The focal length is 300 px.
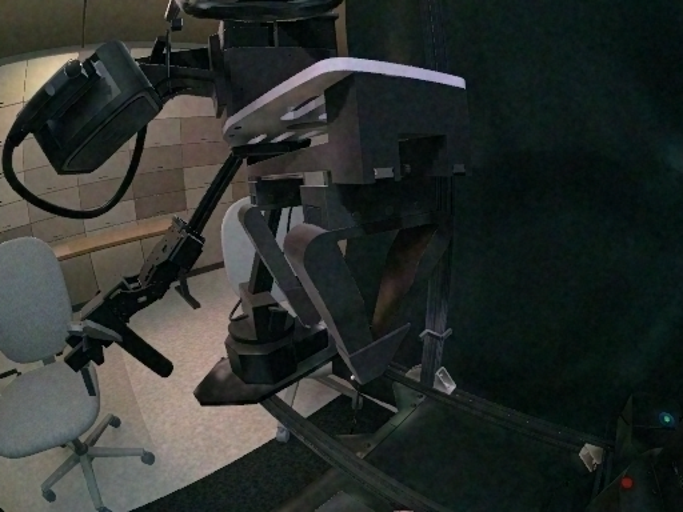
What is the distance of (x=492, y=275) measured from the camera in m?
0.304

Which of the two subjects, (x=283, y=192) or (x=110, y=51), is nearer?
(x=110, y=51)

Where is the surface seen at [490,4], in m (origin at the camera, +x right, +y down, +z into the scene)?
(0.156, -0.264, 0.211)

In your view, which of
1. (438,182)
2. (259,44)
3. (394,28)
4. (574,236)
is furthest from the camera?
(394,28)

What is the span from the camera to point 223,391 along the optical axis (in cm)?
36.0

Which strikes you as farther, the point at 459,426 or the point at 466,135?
the point at 459,426

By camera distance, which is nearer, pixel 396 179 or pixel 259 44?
pixel 396 179

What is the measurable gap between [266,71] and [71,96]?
0.071m

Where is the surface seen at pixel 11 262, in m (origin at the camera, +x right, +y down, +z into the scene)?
(-1.275, 0.023, 0.656)

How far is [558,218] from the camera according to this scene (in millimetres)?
237

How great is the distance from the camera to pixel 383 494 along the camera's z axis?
0.224m

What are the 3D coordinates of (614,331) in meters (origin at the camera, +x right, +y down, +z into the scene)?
(0.296, 0.082, 0.224)

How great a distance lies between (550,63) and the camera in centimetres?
19.6

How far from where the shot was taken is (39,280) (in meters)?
0.751

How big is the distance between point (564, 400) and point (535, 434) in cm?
5.6

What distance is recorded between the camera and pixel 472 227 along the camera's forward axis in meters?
0.316

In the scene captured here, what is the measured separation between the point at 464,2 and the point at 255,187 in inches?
12.62

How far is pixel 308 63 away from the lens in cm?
10.1

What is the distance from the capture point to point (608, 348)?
0.761 ft

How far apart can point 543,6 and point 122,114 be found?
1.144ft

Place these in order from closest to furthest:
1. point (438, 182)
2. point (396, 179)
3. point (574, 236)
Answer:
point (396, 179) → point (574, 236) → point (438, 182)

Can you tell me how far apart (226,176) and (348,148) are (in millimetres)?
331

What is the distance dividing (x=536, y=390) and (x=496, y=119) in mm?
317
